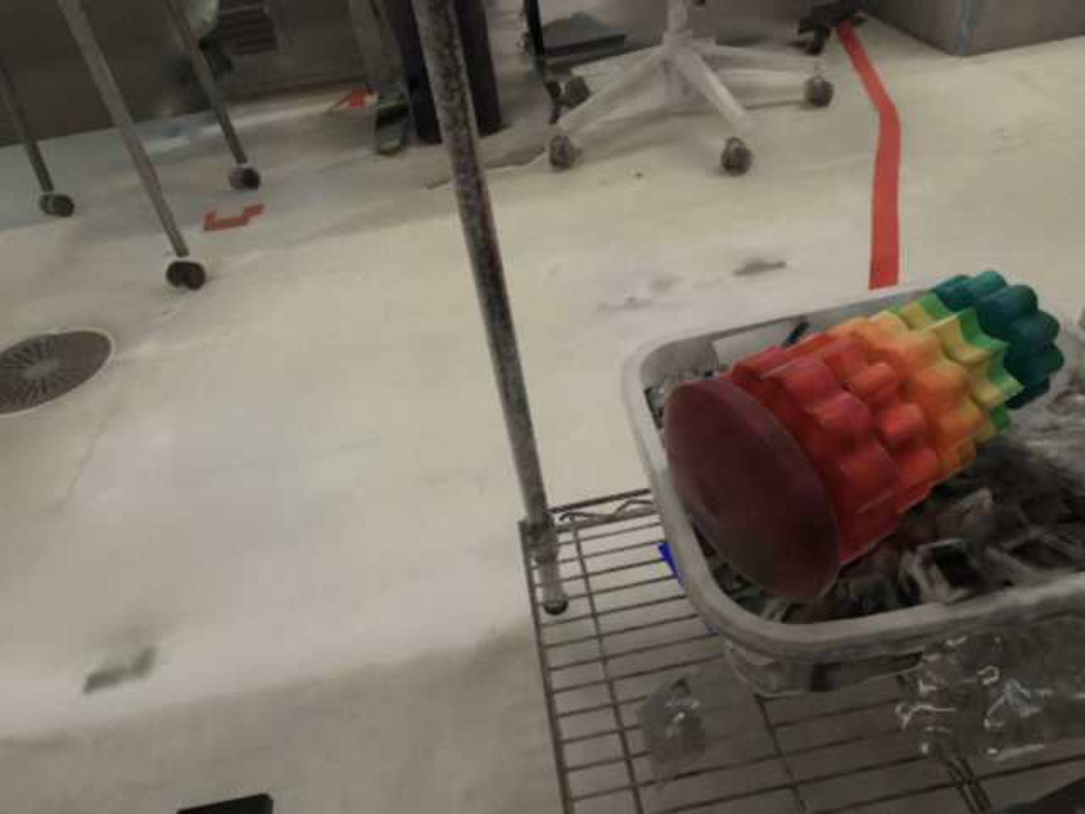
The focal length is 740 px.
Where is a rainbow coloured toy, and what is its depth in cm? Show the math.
Location: (734, 472)
Edge pixels: (680, 385), (820, 595)
Size in pixels = √((820 − 680)² + (595 − 385)²) = 252 px
Physical size ≈ 14.7 cm
Depth = focal length × physical size ÷ size in pixels = 740 × 14.7 ÷ 252 = 43.2 cm
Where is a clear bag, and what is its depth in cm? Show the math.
Location: (719, 696)
Edge pixels: (646, 746), (750, 689)
Size in pixels = √((750 − 646)² + (746 − 689)²) = 119 px
Physical size ≈ 8.7 cm
Depth = focal length × physical size ÷ size in pixels = 740 × 8.7 ÷ 119 = 54.1 cm
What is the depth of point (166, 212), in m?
1.332
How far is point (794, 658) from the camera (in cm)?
42.7
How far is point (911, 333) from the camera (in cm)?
46.3
